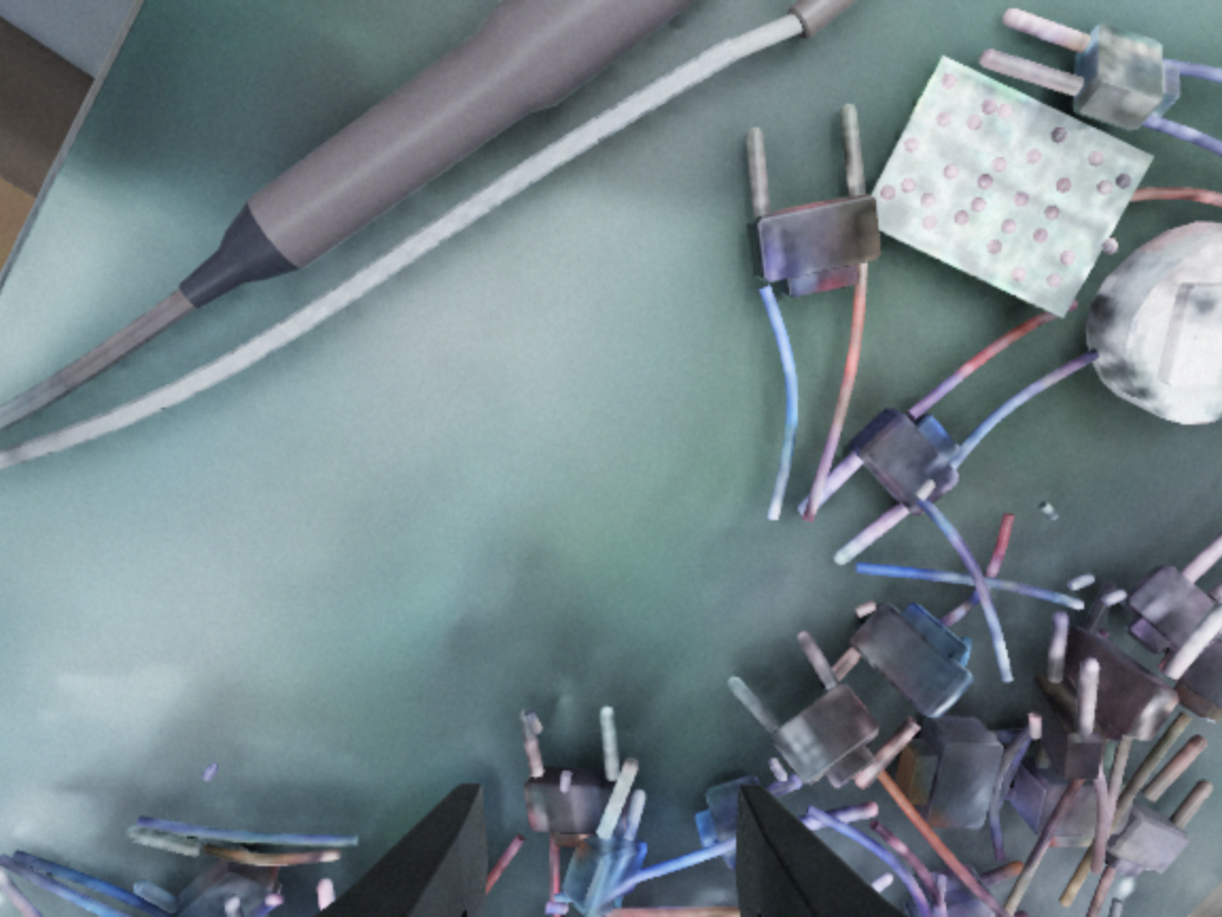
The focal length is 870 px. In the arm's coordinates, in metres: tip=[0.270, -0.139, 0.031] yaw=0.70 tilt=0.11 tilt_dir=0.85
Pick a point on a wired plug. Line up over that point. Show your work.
Wired plug: pixel (879, 444)
Spot straight below the gripper: (564, 553)
Offset right in the image ~ 0.067 m
Offset up in the image ~ 0.025 m
Image right, in the arm's axes = (cos(yaw), sin(yaw)) = (cos(0.70), sin(0.70)) = (0.765, 0.644)
Image up, in the arm's axes = (-sin(yaw), cos(yaw)) = (-0.644, 0.765)
Move = offset right * image right + offset up * image up = 0.067 * (0.765, 0.644) + 0.025 * (-0.644, 0.765) = (0.035, 0.062) m
New position = tip + move = (0.270, -0.139) + (0.035, 0.062) = (0.305, -0.077) m
Length of the move = sqrt(0.035**2 + 0.062**2) = 0.071 m
Lined up already (within 0.02 m)? 0.071 >= 0.02, so no
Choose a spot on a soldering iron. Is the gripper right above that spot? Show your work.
Soldering iron: pixel (353, 177)
Spot straight below the gripper: (564, 553)
Offset right in the image ~ -0.036 m
Offset up in the image ~ 0.080 m
Image right, in the arm's axes = (cos(yaw), sin(yaw)) = (cos(0.70), sin(0.70)) = (0.765, 0.644)
Image up, in the arm's axes = (-sin(yaw), cos(yaw)) = (-0.644, 0.765)
Move = offset right * image right + offset up * image up = -0.036 * (0.765, 0.644) + 0.080 * (-0.644, 0.765) = (-0.079, 0.038) m
New position = tip + move = (0.270, -0.139) + (-0.079, 0.038) = (0.191, -0.101) m
Length of the move = sqrt((-0.079)**2 + 0.038**2) = 0.088 m
Lined up (within 0.02 m)? 0.088 >= 0.02, so no
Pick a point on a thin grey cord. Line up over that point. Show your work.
Thin grey cord: pixel (308, 313)
Spot straight below the gripper: (564, 553)
Offset right in the image ~ -0.047 m
Offset up in the image ~ 0.056 m
Image right, in the arm's axes = (cos(yaw), sin(yaw)) = (cos(0.70), sin(0.70)) = (0.765, 0.644)
Image up, in the arm's axes = (-sin(yaw), cos(yaw)) = (-0.644, 0.765)
Move = offset right * image right + offset up * image up = -0.047 * (0.765, 0.644) + 0.056 * (-0.644, 0.765) = (-0.072, 0.013) m
New position = tip + move = (0.270, -0.139) + (-0.072, 0.013) = (0.198, -0.126) m
Length of the move = sqrt((-0.072)**2 + 0.013**2) = 0.073 m
Lined up already (within 0.02 m)? 0.073 >= 0.02, so no
